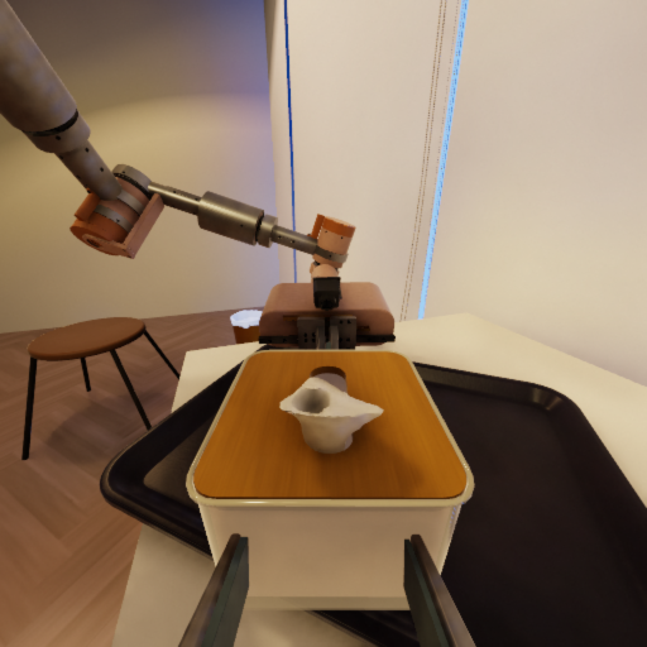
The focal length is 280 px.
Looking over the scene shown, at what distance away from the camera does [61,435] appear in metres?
1.379

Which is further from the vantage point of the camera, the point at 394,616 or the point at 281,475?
the point at 394,616

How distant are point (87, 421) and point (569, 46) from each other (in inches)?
84.72

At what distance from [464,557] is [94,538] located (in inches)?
50.04

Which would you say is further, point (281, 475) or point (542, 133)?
point (542, 133)

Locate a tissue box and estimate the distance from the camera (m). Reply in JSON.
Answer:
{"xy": [344, 525], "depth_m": 0.112}

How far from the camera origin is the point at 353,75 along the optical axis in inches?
44.12

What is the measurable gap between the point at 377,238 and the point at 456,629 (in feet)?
3.711

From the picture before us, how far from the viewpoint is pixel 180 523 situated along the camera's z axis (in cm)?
19.7

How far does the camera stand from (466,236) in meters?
0.706

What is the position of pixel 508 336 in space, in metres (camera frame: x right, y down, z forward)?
(0.349, 0.025, 0.531)

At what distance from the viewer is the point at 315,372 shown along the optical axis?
18.8 cm

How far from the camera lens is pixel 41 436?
54.03 inches

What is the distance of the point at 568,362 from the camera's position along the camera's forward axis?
442 millimetres

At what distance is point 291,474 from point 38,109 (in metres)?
0.411

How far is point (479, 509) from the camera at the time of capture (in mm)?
223

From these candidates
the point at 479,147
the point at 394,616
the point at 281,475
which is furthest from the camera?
the point at 479,147

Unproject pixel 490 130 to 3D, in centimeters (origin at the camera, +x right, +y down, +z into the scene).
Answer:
(36.5, -42.0, 61.4)
